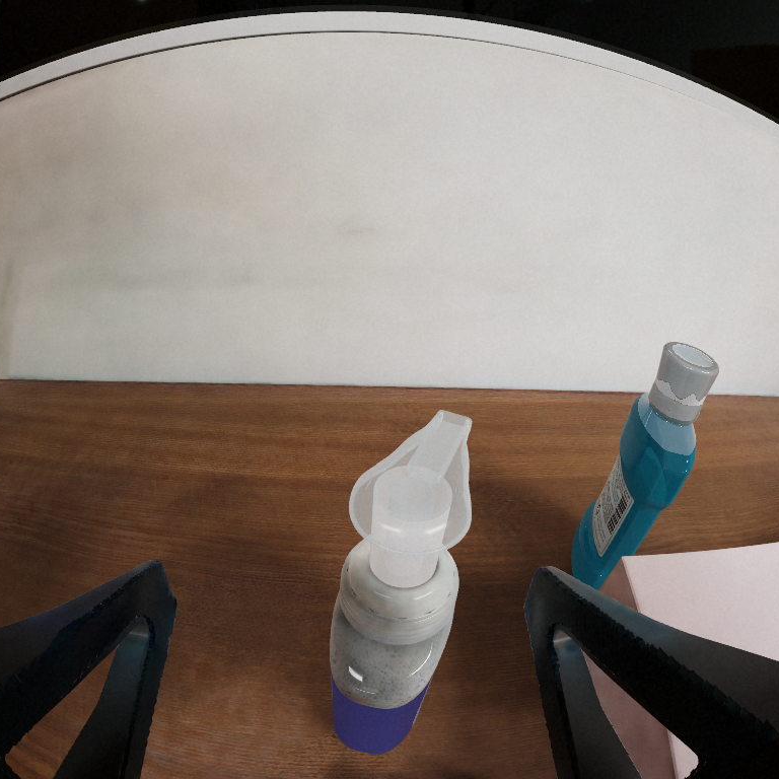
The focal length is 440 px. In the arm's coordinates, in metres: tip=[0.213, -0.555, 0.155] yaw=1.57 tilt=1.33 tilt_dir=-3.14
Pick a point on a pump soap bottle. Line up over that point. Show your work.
Pump soap bottle: pixel (387, 713)
Where the gripper would land: (350, 694)
Offset right in the picture: about 0.013 m
Offset up in the picture: about -0.005 m
Picture right, in the arm's axes = (cos(yaw), sin(yaw)) = (cos(1.57), sin(1.57)) = (0.001, 1.000)
Picture up, in the arm's axes = (-sin(yaw), cos(yaw)) = (-1.000, 0.001)
Move = offset right * picture right + offset up * picture up = 0.013 * (0.001, 1.000) + (-0.005) * (-1.000, 0.001) = (0.005, 0.013) m
Target = tip + move = (0.213, -0.555) + (0.005, 0.013) = (0.218, -0.542) m
Distance to move = sqrt(0.005^2 + 0.013^2) = 0.014 m
Lined up already (within 0.02 m)? 0.014 < 0.02, so yes
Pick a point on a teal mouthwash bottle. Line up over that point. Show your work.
Teal mouthwash bottle: pixel (608, 529)
Where the gripper would land: (350, 694)
Offset right in the picture: about 0.156 m
Offset up in the picture: about 0.099 m
Picture right, in the arm's axes = (cos(yaw), sin(yaw)) = (cos(1.57), sin(1.57)) = (0.001, 1.000)
Picture up, in the arm's axes = (-sin(yaw), cos(yaw)) = (-1.000, 0.001)
Move = offset right * picture right + offset up * picture up = 0.156 * (0.001, 1.000) + 0.099 * (-1.000, 0.001) = (-0.099, 0.156) m
Target = tip + move = (0.213, -0.555) + (-0.099, 0.156) = (0.114, -0.399) m
Distance to move = sqrt((-0.099)^2 + 0.156^2) = 0.185 m
Lined up already (within 0.02 m)? 0.185 >= 0.02, so no
